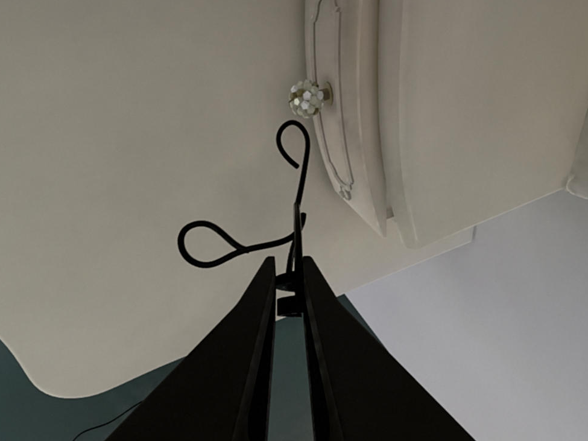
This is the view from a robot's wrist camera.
I need to know which of the point at [382, 362] and the point at [518, 93] is farther from the camera. Answer in JSON.

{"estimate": "point at [518, 93]"}

depth of the point at [461, 190]
Answer in inches. Answer in JSON.

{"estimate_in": 7}

Tell me the distance from the viewpoint to the point at [415, 141]. Answer in inches. Answer in JSON.

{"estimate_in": 6}

What's the as-the-crow-flies distance from the point at [518, 93] to the point at [397, 133], in inches? Answer in JSON.

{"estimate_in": 3}

Depth estimate for the point at [324, 415], please. Answer in inches. Answer in JSON.

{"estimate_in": 3}

Could you check if the point at [397, 133] is closer to the camera than 10 inches? Answer in JSON.

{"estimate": true}

Does the gap between the lens and the point at [347, 29] exceed 8.3 inches? Answer in JSON.

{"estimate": false}

Distance of the point at [415, 141] relative to the point at [461, 190], in inches? Answer in JSON.

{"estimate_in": 2}

